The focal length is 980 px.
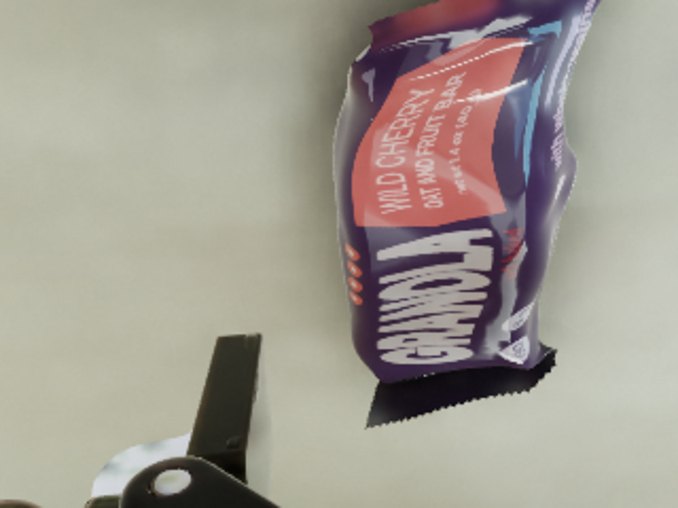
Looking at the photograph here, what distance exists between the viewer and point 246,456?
0.12 meters

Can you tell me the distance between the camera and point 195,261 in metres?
0.21

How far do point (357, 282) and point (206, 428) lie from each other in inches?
2.68

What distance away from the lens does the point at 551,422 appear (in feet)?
0.96

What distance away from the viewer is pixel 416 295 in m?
0.20

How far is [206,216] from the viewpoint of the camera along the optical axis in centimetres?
19.5

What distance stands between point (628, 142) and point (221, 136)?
76mm

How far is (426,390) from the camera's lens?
9.35 inches

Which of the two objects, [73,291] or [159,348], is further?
[159,348]

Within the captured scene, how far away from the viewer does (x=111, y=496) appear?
12.0 centimetres

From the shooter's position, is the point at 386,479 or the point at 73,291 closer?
the point at 73,291

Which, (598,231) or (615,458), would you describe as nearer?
(598,231)

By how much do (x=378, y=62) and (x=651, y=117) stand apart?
0.210ft

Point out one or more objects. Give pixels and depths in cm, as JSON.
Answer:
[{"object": "purple snack bar", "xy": [475, 123], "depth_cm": 15.2}]

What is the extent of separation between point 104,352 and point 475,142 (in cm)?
12.0

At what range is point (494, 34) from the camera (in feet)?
0.46

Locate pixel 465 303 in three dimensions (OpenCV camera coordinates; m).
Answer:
(0.026, 0.010, 0.200)

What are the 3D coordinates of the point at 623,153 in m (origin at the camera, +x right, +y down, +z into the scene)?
(0.055, -0.019, 0.186)
